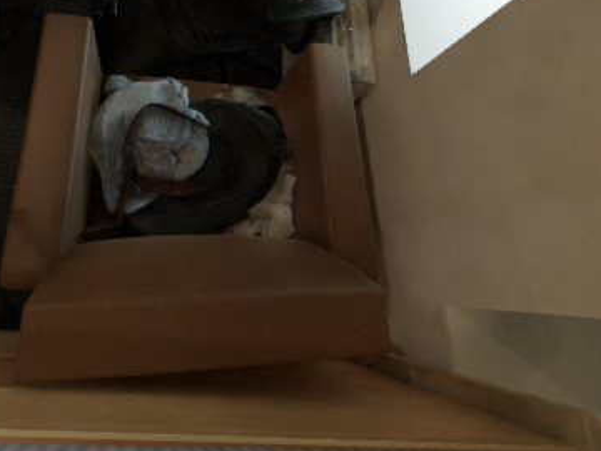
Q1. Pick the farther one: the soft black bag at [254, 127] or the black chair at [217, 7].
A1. the black chair

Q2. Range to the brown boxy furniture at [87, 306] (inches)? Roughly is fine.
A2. 22 inches

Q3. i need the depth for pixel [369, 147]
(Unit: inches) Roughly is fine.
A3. 46 inches

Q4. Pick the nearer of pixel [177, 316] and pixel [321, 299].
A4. pixel [177, 316]

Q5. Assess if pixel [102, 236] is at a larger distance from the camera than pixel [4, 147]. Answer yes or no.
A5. no

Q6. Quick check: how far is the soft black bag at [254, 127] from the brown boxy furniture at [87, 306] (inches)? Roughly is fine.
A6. 24 inches

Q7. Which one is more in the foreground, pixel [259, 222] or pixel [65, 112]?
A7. pixel [65, 112]

